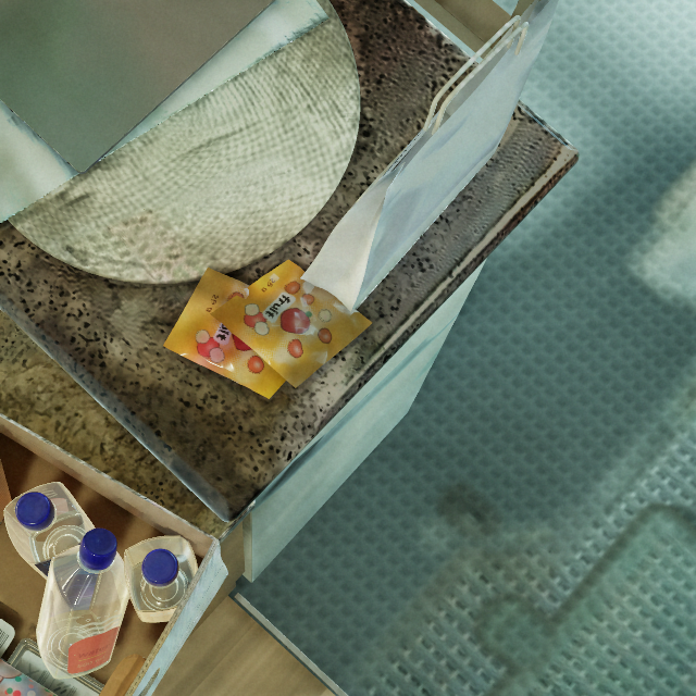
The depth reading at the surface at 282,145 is 1.26 m.
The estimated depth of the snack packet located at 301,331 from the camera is 1.18 m.
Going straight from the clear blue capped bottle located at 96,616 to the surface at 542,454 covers 1.19 m.
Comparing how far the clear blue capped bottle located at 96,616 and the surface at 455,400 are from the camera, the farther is the surface at 455,400.
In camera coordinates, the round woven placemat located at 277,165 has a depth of 1.25 m.
